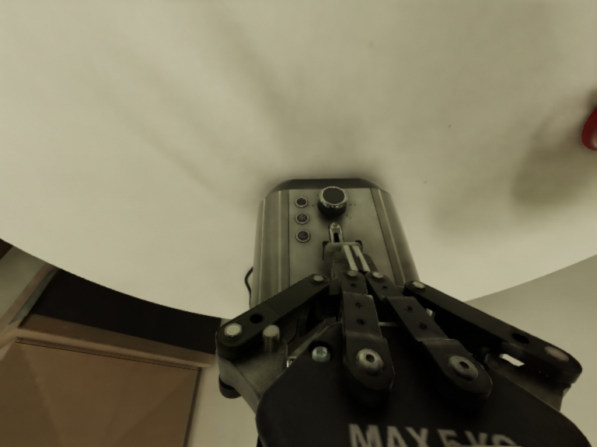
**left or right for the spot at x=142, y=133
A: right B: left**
B

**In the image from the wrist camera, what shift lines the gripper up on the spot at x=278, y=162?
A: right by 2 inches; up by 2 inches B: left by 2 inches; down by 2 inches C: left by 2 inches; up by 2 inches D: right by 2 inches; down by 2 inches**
C

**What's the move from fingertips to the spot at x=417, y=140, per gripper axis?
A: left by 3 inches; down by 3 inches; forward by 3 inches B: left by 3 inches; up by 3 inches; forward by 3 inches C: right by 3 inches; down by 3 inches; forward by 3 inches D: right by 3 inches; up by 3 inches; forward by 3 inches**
D

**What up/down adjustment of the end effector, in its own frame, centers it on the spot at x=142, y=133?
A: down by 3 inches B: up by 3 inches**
B

